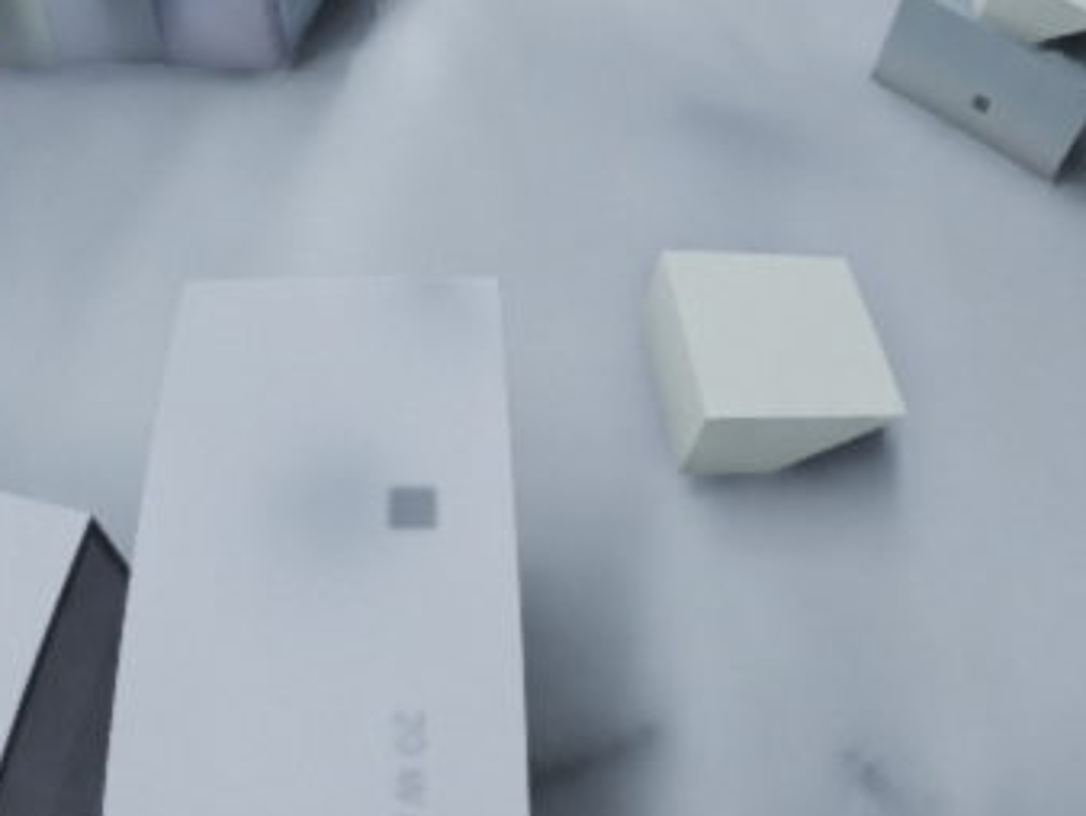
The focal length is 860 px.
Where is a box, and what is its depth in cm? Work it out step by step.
Position in the image: (364, 727)
Edge pixels: (116, 676), (522, 676)
Span in the image = 522 - 116 = 406 px
Real span: about 4.4 cm
Depth = focal length * real span / span in the image = 860 * 4.4 / 406 = 9.3 cm
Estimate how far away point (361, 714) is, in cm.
8.7
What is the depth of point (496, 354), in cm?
10.9
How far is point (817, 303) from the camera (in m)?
0.189
